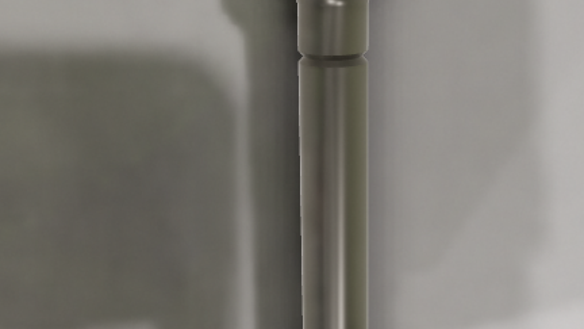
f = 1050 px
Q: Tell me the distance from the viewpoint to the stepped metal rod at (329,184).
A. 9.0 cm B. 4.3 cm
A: A.
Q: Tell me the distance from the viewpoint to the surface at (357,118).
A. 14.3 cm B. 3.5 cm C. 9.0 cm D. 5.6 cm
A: C.
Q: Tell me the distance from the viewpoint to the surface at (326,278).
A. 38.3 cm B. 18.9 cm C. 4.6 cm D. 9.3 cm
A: D.
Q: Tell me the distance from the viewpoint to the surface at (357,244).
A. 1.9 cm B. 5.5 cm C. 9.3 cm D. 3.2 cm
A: C.
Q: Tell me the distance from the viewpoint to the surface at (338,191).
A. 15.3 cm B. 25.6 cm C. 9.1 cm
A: C.
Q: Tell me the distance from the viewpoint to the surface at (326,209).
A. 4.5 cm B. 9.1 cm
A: B.
